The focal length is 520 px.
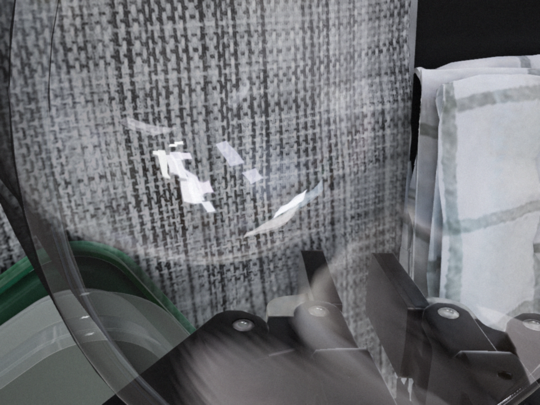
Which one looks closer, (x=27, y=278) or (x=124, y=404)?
(x=124, y=404)

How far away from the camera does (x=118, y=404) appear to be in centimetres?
9.0

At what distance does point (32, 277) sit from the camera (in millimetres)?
136

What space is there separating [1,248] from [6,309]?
0.016 m

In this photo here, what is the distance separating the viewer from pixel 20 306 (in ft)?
0.444

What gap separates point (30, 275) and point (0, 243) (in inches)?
0.43

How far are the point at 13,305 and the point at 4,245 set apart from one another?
0.61 inches

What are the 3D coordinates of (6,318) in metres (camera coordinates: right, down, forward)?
(-0.068, 0.030, 0.135)

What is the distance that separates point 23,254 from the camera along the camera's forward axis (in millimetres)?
138

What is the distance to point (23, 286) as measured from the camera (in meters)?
0.136

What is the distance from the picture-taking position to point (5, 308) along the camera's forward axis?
0.134 metres

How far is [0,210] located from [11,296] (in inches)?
0.88

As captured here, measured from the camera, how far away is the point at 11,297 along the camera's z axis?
0.135 metres

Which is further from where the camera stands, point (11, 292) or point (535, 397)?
point (11, 292)

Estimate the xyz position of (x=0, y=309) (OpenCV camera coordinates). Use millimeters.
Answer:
(-69, 27, 134)

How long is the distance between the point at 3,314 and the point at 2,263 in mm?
13

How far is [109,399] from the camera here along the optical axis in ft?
0.300

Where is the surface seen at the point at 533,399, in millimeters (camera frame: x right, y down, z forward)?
(46, 34, 91)

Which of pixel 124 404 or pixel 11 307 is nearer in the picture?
pixel 124 404

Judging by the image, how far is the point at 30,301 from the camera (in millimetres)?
136
